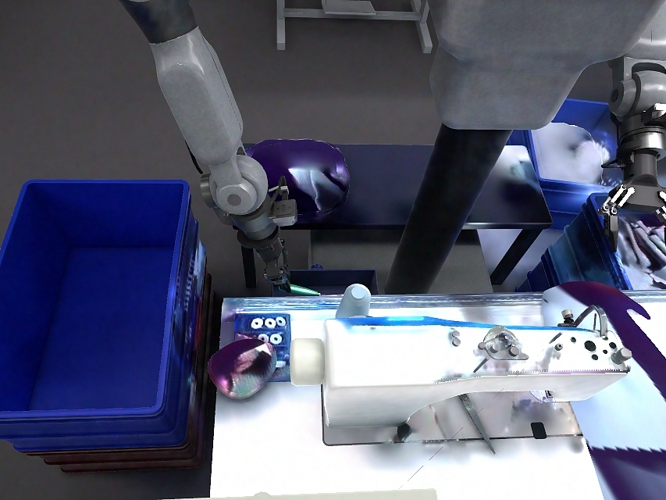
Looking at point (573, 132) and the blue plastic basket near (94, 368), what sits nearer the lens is the blue plastic basket near (94, 368).
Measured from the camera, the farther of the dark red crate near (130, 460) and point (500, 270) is point (500, 270).
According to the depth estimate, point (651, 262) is 1.40 metres from the camera.
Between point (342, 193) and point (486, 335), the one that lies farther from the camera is point (342, 193).
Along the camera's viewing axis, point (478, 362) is 0.73 metres out.
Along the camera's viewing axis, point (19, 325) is 1.19 metres out.
